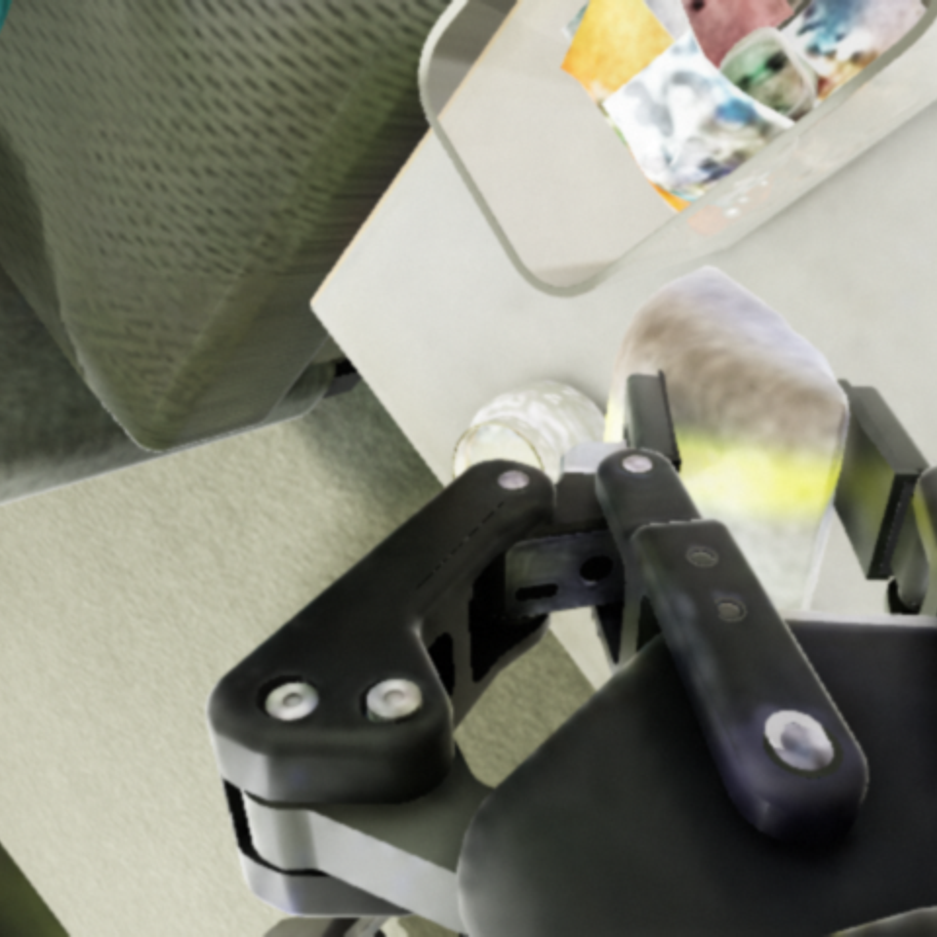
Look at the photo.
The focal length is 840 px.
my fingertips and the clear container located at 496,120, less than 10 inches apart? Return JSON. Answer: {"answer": true}
